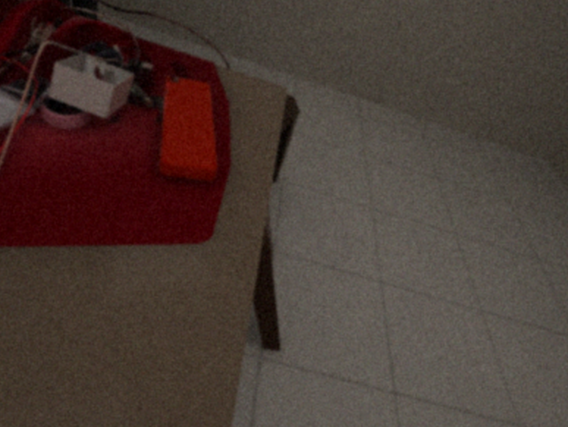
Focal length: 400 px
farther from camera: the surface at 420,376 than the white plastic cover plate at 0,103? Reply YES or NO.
YES
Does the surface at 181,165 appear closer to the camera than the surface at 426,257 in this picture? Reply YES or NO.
YES
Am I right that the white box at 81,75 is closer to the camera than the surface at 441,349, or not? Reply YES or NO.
YES
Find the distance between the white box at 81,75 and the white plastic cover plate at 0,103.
Around 0.4 feet
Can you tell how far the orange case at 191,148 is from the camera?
Around 1.8 feet
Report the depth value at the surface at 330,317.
Around 4.7 feet
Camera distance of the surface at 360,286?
Around 5.2 feet
